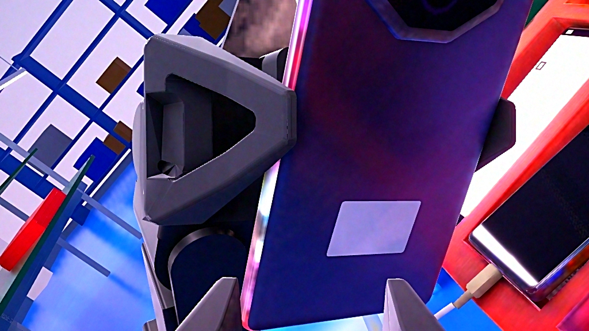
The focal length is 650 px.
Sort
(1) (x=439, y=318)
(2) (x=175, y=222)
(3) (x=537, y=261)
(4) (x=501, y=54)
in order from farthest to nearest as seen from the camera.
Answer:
1. (1) (x=439, y=318)
2. (3) (x=537, y=261)
3. (2) (x=175, y=222)
4. (4) (x=501, y=54)

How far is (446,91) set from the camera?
0.662 ft

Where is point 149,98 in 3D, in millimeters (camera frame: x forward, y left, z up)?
(229, 51, 23)

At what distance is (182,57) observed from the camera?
214 mm

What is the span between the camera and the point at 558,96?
426mm

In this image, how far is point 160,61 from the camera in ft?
0.73

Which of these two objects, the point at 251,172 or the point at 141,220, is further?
the point at 141,220

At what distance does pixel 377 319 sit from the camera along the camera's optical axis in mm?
1938

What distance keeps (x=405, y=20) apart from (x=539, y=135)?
0.25 m

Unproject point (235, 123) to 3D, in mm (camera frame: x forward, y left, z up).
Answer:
(272, 25, 18)

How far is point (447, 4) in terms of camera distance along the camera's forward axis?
18.4 centimetres

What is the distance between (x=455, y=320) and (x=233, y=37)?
1512mm

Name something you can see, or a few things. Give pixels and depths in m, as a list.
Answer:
- cable plug (477, 288): 0.345 m

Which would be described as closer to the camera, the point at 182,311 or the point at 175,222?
the point at 175,222

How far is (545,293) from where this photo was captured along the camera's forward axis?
12.28 inches

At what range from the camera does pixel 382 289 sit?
232mm

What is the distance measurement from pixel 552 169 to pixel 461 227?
2.66 inches

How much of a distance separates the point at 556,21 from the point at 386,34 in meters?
0.35
